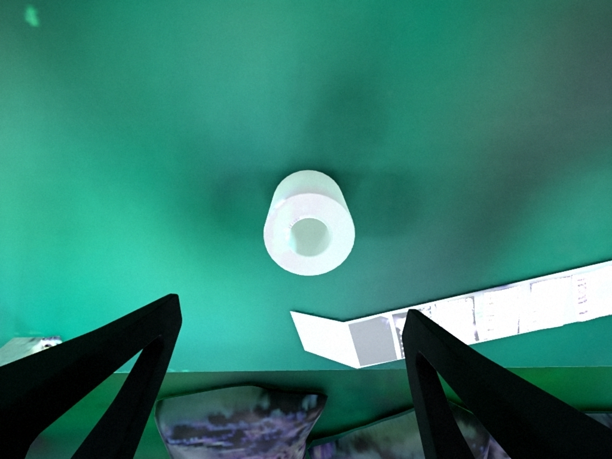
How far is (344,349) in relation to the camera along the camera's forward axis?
1.020ft

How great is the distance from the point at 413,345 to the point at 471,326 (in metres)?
0.237

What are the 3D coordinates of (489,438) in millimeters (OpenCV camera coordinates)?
(213, 243, 359)

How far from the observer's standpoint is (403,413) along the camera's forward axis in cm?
36.8

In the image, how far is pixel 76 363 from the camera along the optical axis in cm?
6.4

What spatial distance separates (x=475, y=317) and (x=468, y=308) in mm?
15

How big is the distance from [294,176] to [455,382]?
6.92 inches

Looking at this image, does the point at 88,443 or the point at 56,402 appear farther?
the point at 88,443

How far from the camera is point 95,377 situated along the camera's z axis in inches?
2.79

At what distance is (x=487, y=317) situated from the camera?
0.295 m

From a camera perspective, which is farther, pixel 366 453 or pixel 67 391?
pixel 366 453

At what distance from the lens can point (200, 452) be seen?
0.332 m

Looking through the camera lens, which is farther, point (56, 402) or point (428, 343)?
point (428, 343)

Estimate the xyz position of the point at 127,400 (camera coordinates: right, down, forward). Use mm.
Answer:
(-52, 50, 91)

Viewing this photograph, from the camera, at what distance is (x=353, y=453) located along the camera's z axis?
36.5 cm

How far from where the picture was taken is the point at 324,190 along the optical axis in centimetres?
19.4
